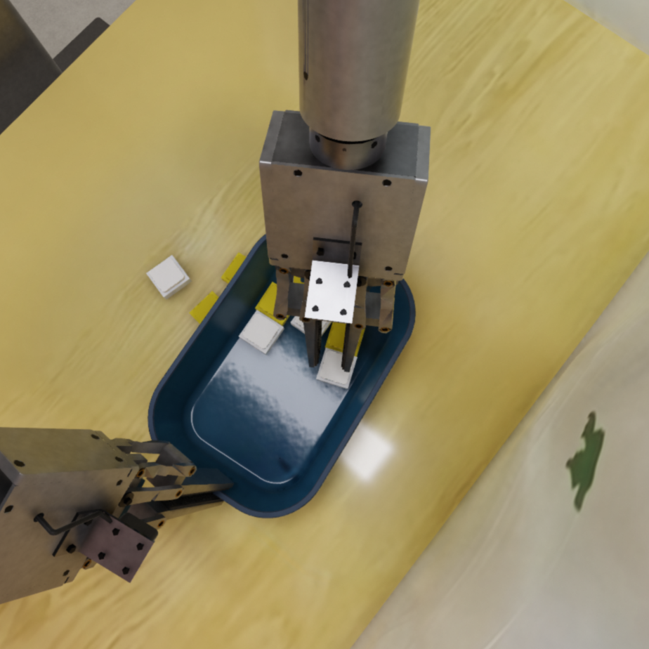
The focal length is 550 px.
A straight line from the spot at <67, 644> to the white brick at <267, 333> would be 32.6 cm long.
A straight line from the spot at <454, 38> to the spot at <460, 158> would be 14.3 cm long.
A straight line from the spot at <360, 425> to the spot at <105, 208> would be 34.1 cm long.
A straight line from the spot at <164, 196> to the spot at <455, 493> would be 41.1 cm long.
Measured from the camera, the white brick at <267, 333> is 52.0 cm away.
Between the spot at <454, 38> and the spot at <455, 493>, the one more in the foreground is the spot at <455, 493>.
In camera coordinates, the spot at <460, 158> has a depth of 57.3 cm.
